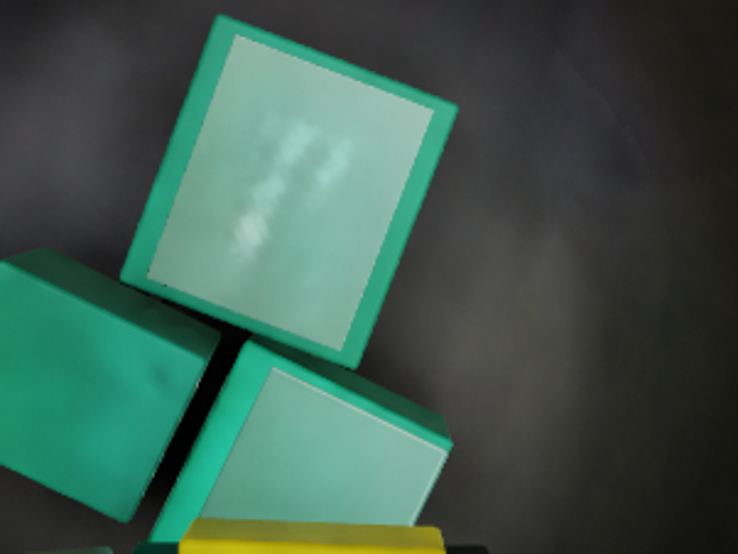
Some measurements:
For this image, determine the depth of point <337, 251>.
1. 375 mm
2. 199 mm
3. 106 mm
2
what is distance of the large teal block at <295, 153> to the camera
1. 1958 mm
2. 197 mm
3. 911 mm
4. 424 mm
2
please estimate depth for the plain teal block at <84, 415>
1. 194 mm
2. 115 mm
1
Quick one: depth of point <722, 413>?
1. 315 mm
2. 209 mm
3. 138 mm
2
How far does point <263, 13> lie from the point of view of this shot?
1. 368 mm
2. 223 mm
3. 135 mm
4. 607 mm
2
